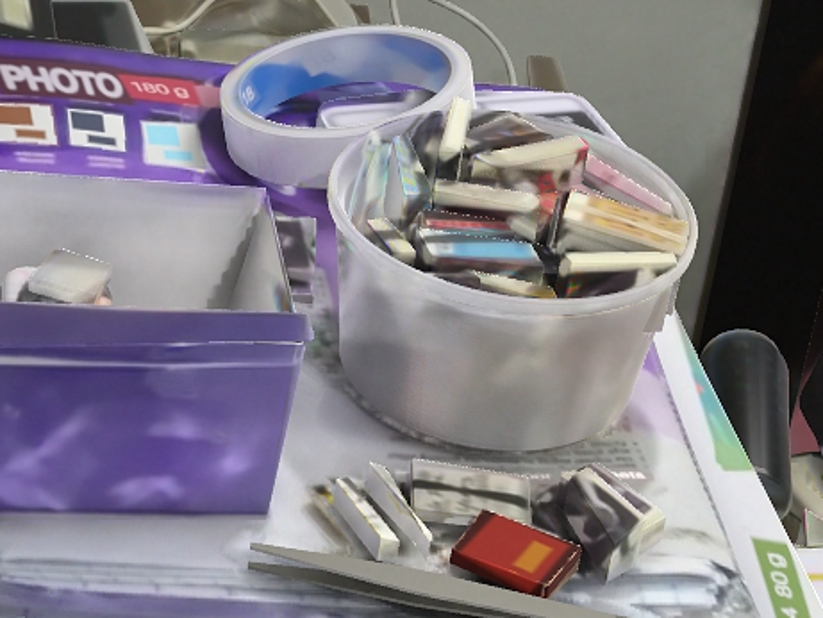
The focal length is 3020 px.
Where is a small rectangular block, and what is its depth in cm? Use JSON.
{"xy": [609, 518], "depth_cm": 88.1}
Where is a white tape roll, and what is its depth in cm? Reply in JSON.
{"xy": [274, 72], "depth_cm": 107.9}
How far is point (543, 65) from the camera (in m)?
2.038
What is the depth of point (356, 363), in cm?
93.6
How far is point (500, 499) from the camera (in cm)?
89.9
